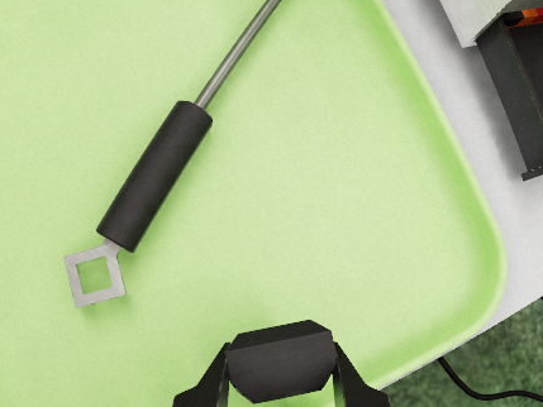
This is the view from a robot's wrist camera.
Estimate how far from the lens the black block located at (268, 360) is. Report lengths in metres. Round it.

around 0.15 meters

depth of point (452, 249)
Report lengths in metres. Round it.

around 0.24 meters

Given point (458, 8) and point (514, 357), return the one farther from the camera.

point (514, 357)

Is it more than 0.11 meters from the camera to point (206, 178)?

yes

